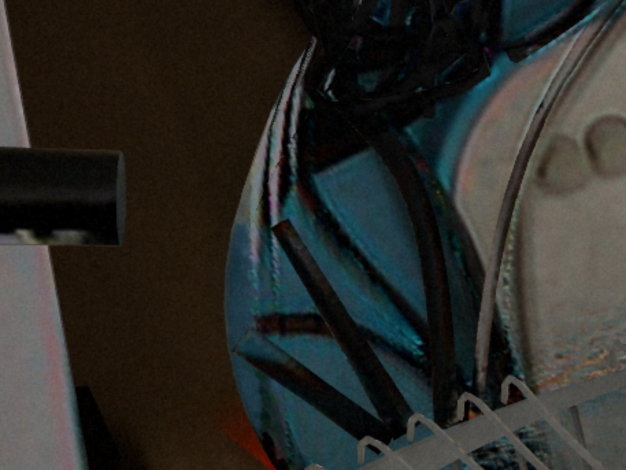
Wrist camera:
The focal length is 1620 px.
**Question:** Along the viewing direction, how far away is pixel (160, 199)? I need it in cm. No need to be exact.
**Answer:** 53 cm

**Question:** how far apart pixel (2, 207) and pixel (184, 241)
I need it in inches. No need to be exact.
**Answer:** 15 in

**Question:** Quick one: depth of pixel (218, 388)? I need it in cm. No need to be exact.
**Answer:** 58 cm

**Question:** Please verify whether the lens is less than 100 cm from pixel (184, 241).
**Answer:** yes

